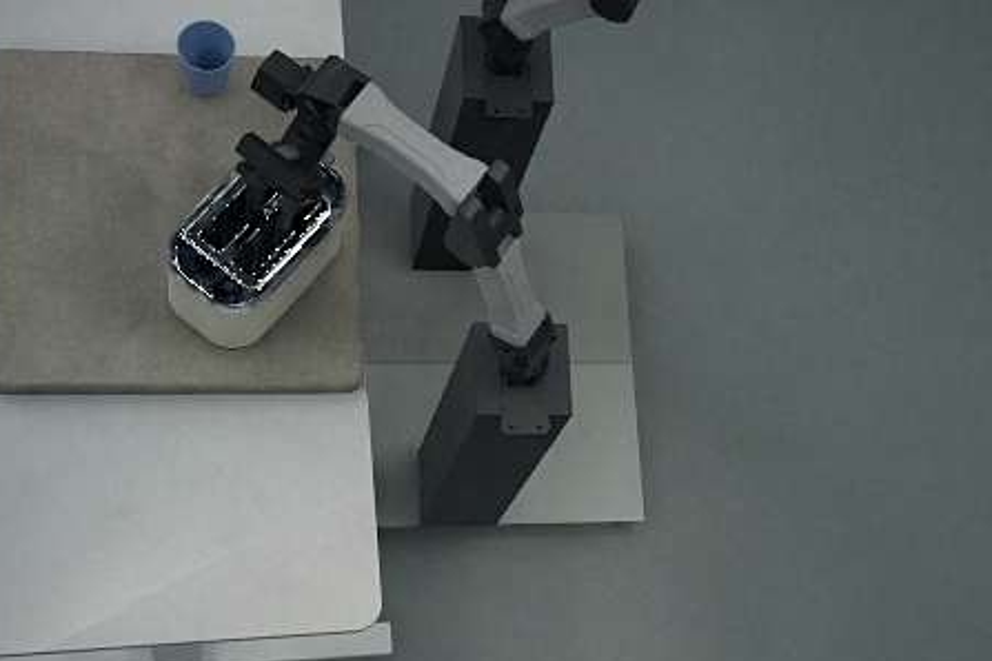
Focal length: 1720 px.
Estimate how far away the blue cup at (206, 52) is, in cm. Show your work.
True size ≈ 11.1 cm
Endpoints: (206, 20), (206, 97)
Size in the image = 97 - 20 = 77 px
Distance from the camera = focal length · true size / size in the image = 1720 · 11.1 / 77 = 247.9 cm
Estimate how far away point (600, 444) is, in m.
3.268
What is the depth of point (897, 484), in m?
3.455
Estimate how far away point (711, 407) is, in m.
3.415
